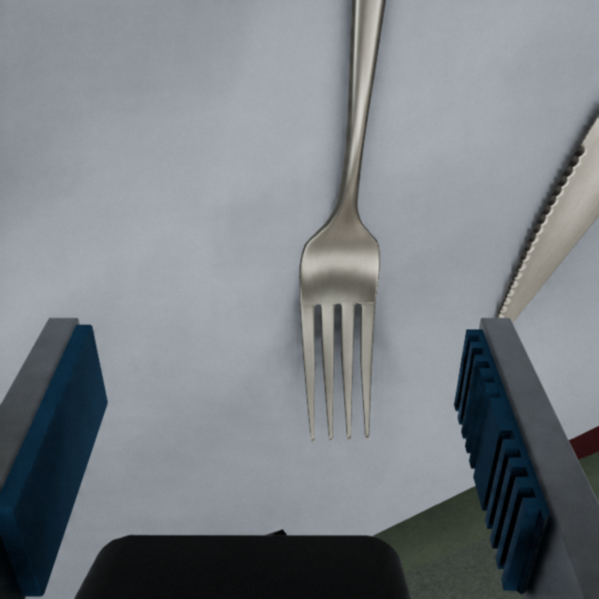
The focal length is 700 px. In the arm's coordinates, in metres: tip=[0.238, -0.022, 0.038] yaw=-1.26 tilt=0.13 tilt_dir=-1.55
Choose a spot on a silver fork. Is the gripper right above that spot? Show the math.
Silver fork: pixel (343, 256)
Where the gripper would land: (257, 219)
Error right in the image ~ 0.025 m
Error up in the image ~ -0.014 m
Image right, in the arm's axes = (cos(yaw), sin(yaw)) = (cos(-1.26), sin(-1.26)) = (0.306, -0.952)
Image up, in the arm's axes = (-sin(yaw), cos(yaw)) = (0.952, 0.306)
Move = error right * image right + error up * image up = 0.025 * (0.306, -0.952) + (-0.014) * (0.952, 0.306) = (-0.006, -0.028) m
New position = tip + move = (0.238, -0.022) + (-0.006, -0.028) = (0.232, -0.050) m
Distance to move = sqrt((-0.006)**2 + (-0.028)**2) = 0.029 m
Lined up (within 0.02 m)? 0.029 >= 0.02, so no
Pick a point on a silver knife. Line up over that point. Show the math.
Silver knife: pixel (581, 205)
Where the gripper would land: (257, 219)
Error right in the image ~ 0.093 m
Error up in the image ~ -0.001 m
Image right, in the arm's axes = (cos(yaw), sin(yaw)) = (cos(-1.26), sin(-1.26)) = (0.306, -0.952)
Image up, in the arm's axes = (-sin(yaw), cos(yaw)) = (0.952, 0.306)
Move = error right * image right + error up * image up = 0.093 * (0.306, -0.952) + (-0.001) * (0.952, 0.306) = (0.028, -0.089) m
New position = tip + move = (0.238, -0.022) + (0.028, -0.089) = (0.266, -0.111) m
Distance to move = sqrt(0.028**2 + (-0.089)**2) = 0.093 m
Lined up before the move (within 0.02 m)? 0.093 >= 0.02, so no
